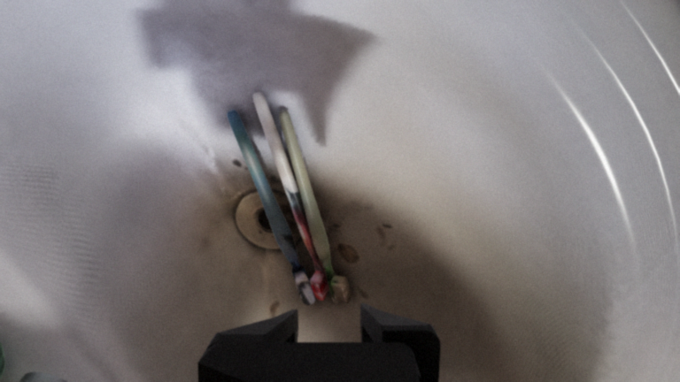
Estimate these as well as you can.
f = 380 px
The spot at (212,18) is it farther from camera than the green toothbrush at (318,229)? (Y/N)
N
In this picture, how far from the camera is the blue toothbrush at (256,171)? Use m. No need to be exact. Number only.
0.28
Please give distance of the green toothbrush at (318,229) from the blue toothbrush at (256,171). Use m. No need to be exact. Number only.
0.07
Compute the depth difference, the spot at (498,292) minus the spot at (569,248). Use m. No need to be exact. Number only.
0.08
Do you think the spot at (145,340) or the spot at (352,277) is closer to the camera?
spot at (145,340)
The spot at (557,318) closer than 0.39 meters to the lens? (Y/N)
Y
